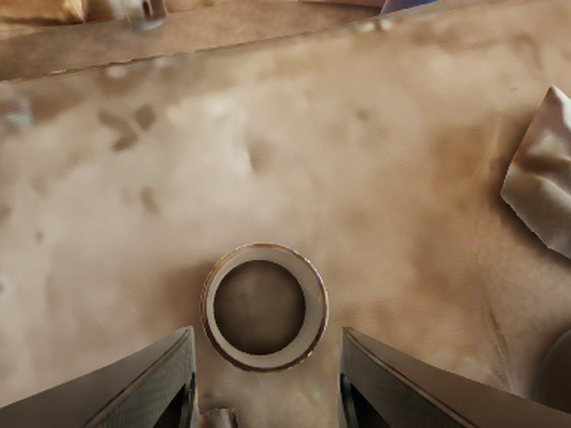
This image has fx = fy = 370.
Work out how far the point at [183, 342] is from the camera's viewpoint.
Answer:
0.080m.
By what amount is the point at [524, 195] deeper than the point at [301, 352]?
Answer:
0.069m.
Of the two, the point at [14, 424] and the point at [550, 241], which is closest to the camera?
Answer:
The point at [14, 424].
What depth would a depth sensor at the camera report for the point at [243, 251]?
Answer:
0.179m.
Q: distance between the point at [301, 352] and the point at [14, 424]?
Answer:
0.145m.
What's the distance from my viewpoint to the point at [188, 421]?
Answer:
0.082m.
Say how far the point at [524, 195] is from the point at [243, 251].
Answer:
0.180m.
